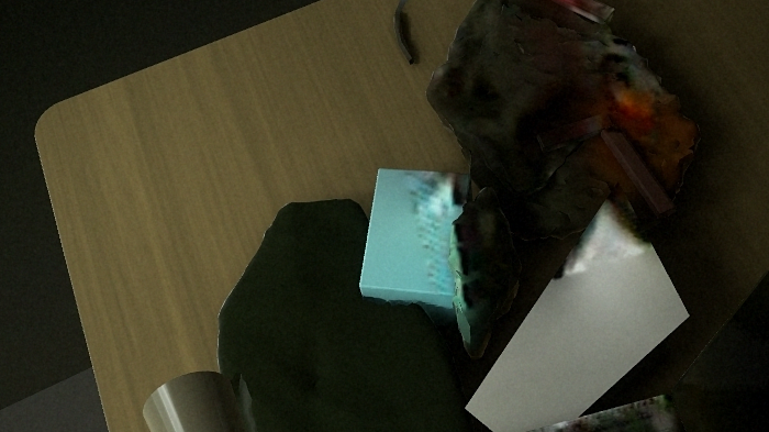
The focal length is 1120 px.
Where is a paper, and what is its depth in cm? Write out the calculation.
Position in the image: (561, 330)
Edge pixels: (540, 296), (637, 362)
Span in the image = √((637 − 540)² + (362 − 296)²) = 117 px
True span ≈ 11.2 cm
Distance from the camera = focal length × true span / span in the image = 1120 × 11.2 / 117 = 107.2 cm
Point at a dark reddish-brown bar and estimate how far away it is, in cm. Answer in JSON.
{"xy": [664, 206], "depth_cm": 115.3}
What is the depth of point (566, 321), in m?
1.089
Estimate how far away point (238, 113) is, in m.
1.398
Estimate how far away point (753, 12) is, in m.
1.313
